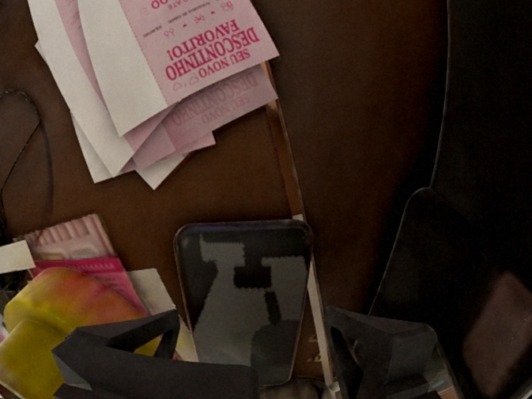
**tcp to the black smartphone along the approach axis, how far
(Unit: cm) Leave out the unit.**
0.9

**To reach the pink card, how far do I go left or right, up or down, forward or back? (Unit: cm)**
left 9.1; up 2.4; forward 0.8

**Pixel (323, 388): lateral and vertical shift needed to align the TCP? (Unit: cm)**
right 6.3; down 10.3

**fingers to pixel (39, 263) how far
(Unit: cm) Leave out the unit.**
16.9

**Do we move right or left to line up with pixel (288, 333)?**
right

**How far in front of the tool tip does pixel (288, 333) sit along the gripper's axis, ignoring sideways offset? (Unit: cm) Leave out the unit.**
1.3

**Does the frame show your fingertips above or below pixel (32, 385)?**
above

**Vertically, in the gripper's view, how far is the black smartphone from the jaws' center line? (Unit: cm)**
up 0.1

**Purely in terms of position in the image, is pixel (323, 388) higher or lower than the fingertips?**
lower

